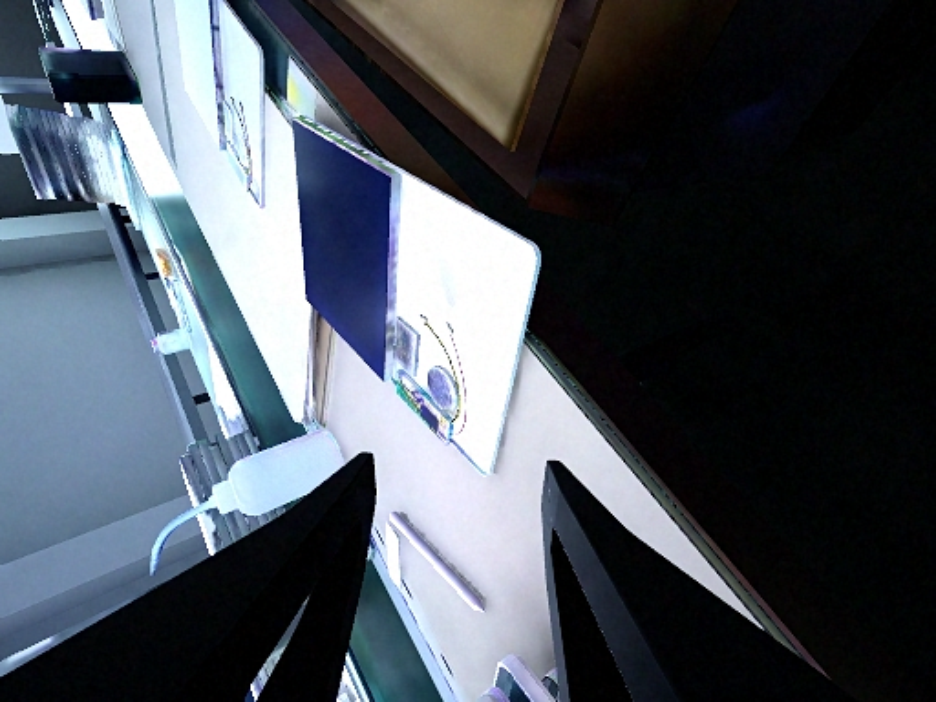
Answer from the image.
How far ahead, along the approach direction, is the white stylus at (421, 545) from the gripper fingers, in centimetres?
about 19cm
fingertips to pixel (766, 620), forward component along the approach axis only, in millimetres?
about 27mm
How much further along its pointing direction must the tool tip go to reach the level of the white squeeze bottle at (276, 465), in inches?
about 11in
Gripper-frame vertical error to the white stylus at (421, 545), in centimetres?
25cm down
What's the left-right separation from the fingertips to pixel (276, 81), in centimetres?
17cm left
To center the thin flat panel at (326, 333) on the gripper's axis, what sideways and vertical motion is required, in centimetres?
14cm left / 12cm down
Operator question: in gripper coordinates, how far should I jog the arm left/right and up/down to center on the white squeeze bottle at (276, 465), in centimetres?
20cm left / 25cm down
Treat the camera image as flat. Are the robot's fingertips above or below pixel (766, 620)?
above
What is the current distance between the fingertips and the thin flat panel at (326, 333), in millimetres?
about 372mm
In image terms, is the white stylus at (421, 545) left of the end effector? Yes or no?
yes
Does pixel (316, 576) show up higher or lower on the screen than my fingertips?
lower
